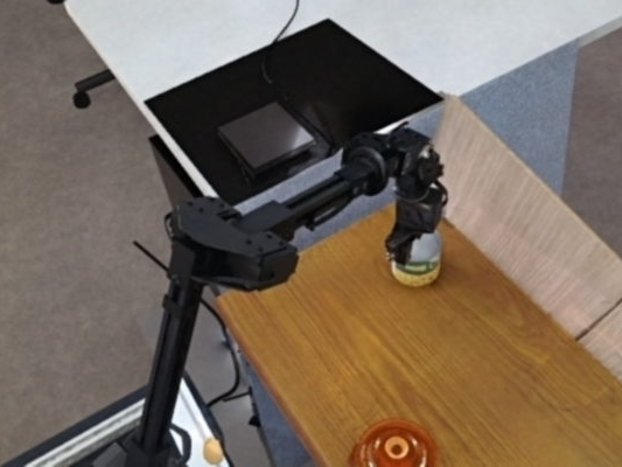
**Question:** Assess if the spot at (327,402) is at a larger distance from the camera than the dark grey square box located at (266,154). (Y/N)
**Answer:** N.

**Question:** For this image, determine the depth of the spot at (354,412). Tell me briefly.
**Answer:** Somewhere near 821 millimetres.

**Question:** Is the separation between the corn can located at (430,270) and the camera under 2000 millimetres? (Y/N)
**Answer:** Y.

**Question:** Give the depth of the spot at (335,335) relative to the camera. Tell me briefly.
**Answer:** About 893 millimetres.

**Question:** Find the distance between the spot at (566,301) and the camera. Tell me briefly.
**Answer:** Roughly 838 millimetres from the viewpoint.

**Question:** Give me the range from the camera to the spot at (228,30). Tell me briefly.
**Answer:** Looks like 1354 millimetres.

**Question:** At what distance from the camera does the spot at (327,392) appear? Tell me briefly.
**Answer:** The depth is 841 millimetres.

